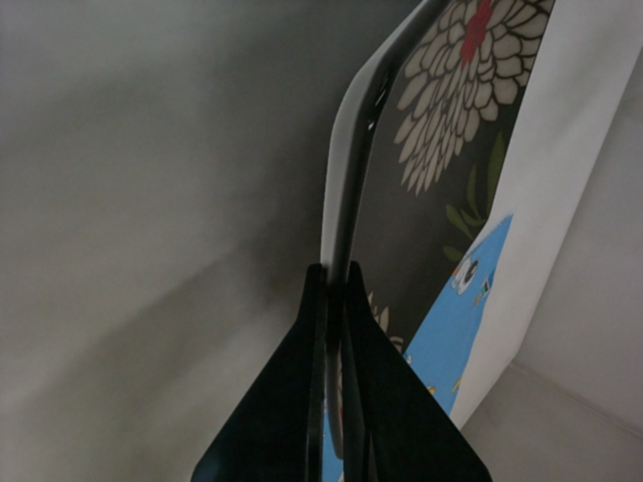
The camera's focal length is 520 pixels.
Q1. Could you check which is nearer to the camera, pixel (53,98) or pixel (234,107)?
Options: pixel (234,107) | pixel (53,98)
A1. pixel (53,98)

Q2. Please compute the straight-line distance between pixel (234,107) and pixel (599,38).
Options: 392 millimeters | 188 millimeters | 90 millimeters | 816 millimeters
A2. 392 millimeters

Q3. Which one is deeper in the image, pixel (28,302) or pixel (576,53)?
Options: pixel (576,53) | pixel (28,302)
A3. pixel (576,53)

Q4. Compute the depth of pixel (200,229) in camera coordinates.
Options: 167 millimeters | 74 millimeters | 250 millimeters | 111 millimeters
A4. 167 millimeters

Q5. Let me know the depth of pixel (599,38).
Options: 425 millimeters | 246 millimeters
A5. 425 millimeters

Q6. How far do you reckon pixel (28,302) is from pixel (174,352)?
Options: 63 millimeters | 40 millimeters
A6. 63 millimeters

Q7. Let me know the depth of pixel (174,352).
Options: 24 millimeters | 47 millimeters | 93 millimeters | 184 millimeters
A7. 184 millimeters

